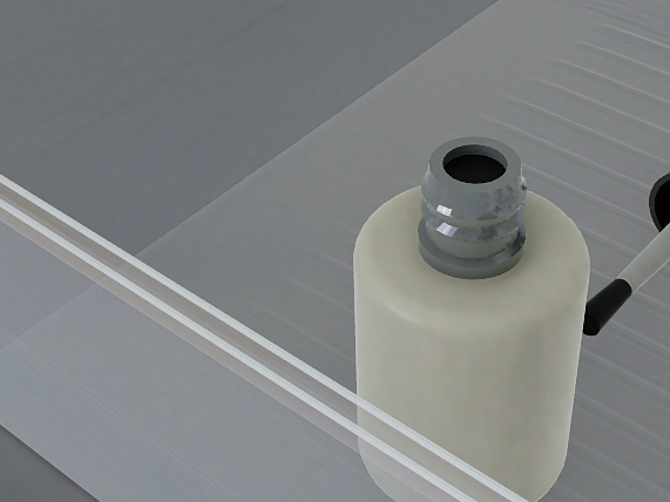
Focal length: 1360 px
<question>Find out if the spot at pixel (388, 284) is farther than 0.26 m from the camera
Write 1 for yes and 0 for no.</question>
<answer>0</answer>
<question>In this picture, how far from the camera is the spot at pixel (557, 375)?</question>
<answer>roughly 0.170 m</answer>
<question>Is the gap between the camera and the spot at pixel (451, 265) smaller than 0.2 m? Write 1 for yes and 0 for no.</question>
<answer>1</answer>
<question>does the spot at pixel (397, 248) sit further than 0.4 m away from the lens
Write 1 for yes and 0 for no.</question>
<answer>0</answer>
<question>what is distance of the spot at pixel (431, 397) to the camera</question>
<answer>roughly 0.168 m</answer>
